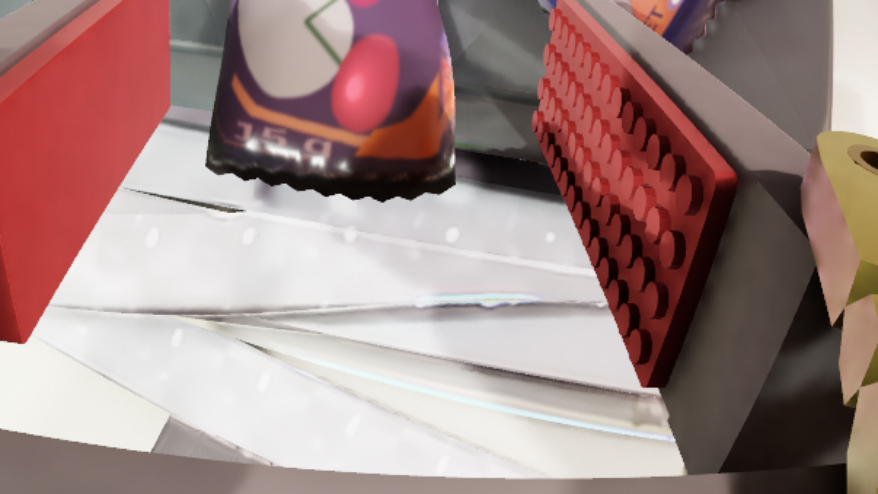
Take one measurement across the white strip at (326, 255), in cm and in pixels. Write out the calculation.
True size ≈ 1.9 cm
Endpoints: (326, 226), (327, 308)
Size in the image = √((327 - 326)² + (308 - 226)²) = 82 px
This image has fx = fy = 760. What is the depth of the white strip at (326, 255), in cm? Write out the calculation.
Depth = focal length · true size / size in the image = 760 · 1.9 / 82 = 17.6 cm
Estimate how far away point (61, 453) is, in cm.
2.5
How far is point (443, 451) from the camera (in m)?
0.163
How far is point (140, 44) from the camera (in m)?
0.090
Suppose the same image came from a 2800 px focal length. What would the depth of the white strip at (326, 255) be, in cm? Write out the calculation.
Depth = focal length · true size / size in the image = 2800 · 1.9 / 82 = 64.9 cm
